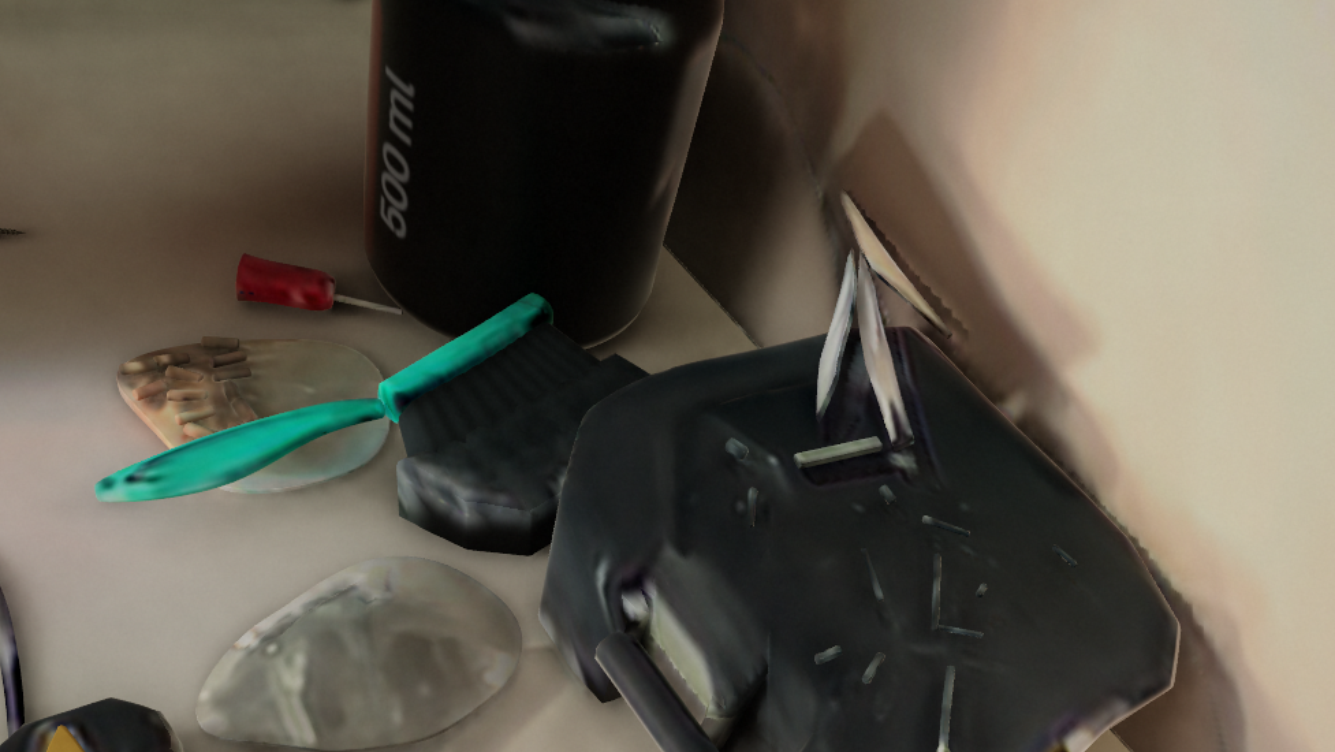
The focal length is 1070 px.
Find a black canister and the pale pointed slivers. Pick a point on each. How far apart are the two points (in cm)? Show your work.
Black canister: pixel (487, 37), depth ≈ 43.3 cm
Pale pointed slivers: pixel (887, 404), depth ≈ 44.2 cm
Offset across the image ≈ 22.0 cm
Depth offset = 44.2 - 43.3 = 0.9 cm
Distance = √(offset across the image² + depth offset²) = √(22.0² + 0.9²) = 22.0 cm
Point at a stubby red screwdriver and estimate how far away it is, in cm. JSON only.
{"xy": [278, 290], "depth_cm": 52.8}
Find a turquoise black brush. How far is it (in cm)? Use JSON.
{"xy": [484, 404], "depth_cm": 48.1}
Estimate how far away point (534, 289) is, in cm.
52.6
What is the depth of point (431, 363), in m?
0.47
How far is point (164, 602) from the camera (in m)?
0.42
